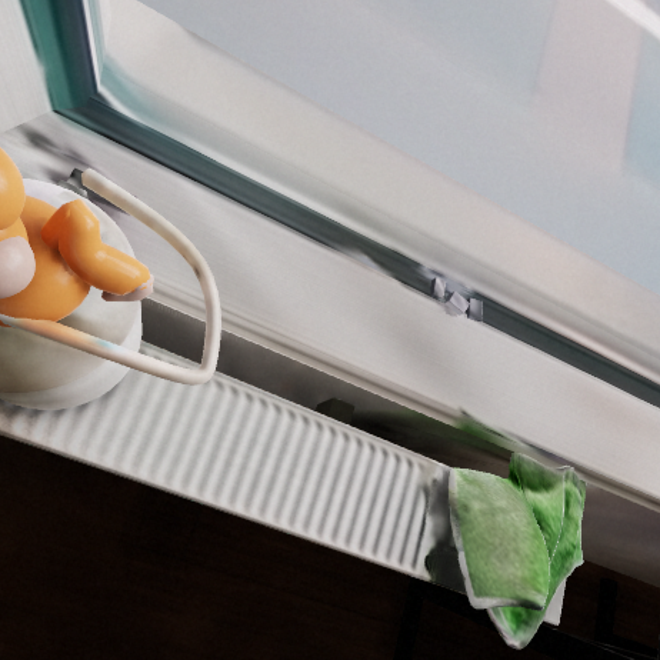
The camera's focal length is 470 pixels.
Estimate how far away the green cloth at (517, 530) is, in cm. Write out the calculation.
Real size ≈ 16.9 cm
Edge pixels: (517, 453), (517, 648)
Apparent size = 648 - 453 = 195 px
Depth = focal length · real size / apparent size = 470 · 16.9 / 195 = 40.7 cm
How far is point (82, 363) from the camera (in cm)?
25.4
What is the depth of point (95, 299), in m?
0.25
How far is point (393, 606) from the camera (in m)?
1.10
